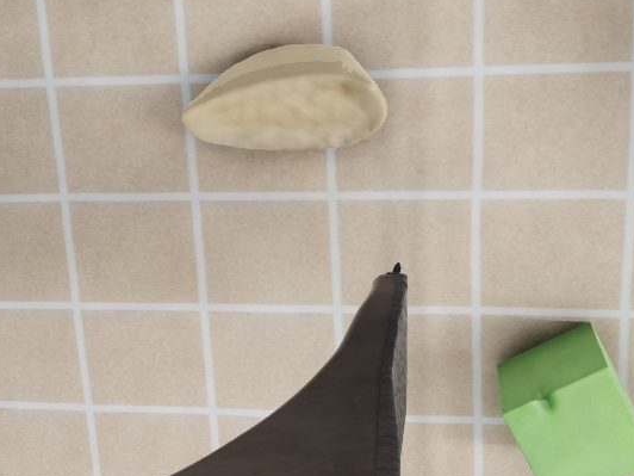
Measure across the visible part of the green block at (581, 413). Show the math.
Real span: about 3.5 cm
Endpoints: (517, 443), (626, 392)
Span in pixels = sqrt((626 - 517)^2 + (443 - 392)^2) = 120 px
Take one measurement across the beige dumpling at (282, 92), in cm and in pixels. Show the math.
Real span: about 3.2 cm
Endpoints: (281, 46), (285, 149)
Span in pixels = sqrt((285 - 281)^2 + (149 - 46)^2) = 103 px
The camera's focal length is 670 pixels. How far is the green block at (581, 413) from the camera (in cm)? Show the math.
Depth = focal length * real span / span in pixels = 670 * 3.5 / 120 = 19.5 cm
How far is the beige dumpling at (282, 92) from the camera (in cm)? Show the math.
Depth = focal length * real span / span in pixels = 670 * 3.2 / 103 = 20.8 cm
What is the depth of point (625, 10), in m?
0.199
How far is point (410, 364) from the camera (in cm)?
22.8
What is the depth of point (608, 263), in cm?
21.4
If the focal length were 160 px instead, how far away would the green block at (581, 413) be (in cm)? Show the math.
Depth = focal length * real span / span in pixels = 160 * 3.5 / 120 = 4.7 cm
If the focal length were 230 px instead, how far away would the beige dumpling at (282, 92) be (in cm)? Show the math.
Depth = focal length * real span / span in pixels = 230 * 3.2 / 103 = 7.1 cm
